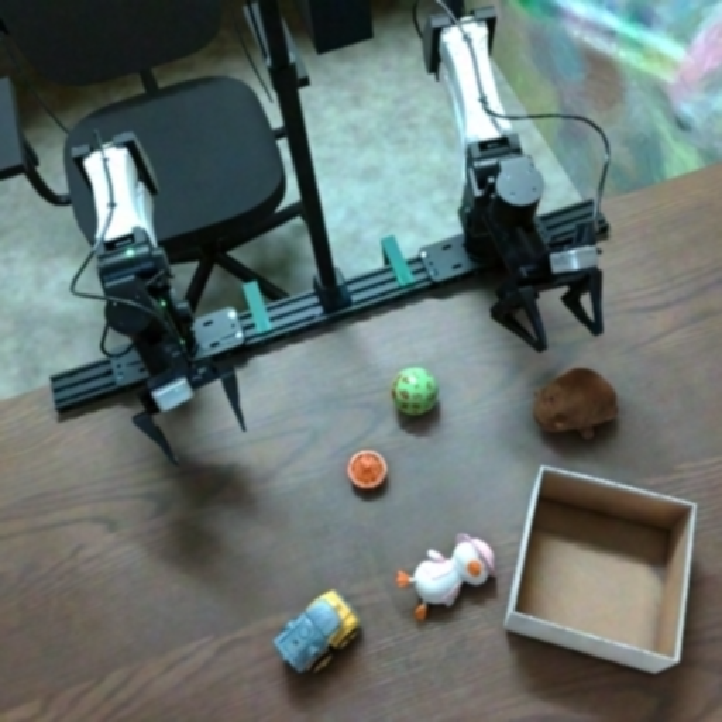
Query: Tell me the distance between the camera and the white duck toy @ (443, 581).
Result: 93.5 centimeters
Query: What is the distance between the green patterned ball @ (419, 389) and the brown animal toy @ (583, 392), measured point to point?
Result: 21.6 centimeters
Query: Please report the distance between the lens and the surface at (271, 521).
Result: 104.0 centimeters
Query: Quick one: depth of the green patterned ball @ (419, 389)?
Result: 104.5 centimeters
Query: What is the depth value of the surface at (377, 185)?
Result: 226.7 centimeters
